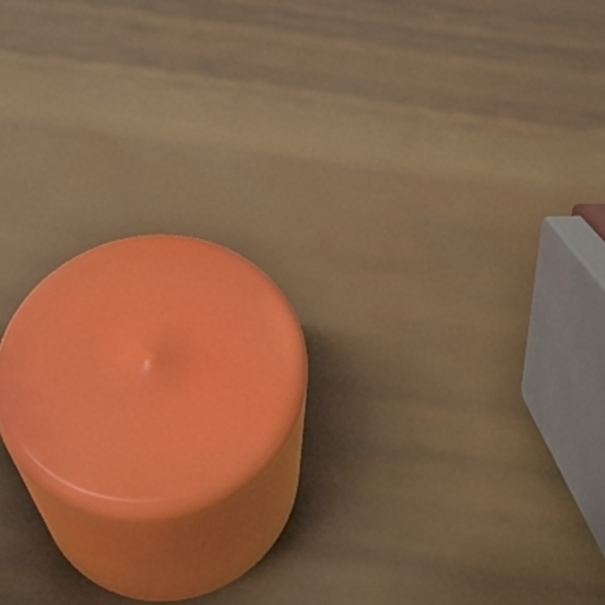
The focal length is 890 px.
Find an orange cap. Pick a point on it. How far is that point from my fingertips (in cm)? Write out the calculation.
Where the fingertips would meet: pixel (210, 308), depth: about 7.8 cm
Orange cap: pixel (178, 348), depth: about 7.6 cm
Ahead = object depth - fingertip depth = 7.6 - 7.8 = -0.2 cm
Right of the fingertips: about -0.3 cm
Down from the fingertips: about 0.3 cm
Straight-line distance = sqrt(ahead^2 + right^2 + down^2) = sqrt((-0.2)^2 + (-0.3)^2 + 0.3^2) = 0.5 cm
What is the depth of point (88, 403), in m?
0.072
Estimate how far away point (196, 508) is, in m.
0.068
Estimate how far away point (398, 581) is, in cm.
8.8
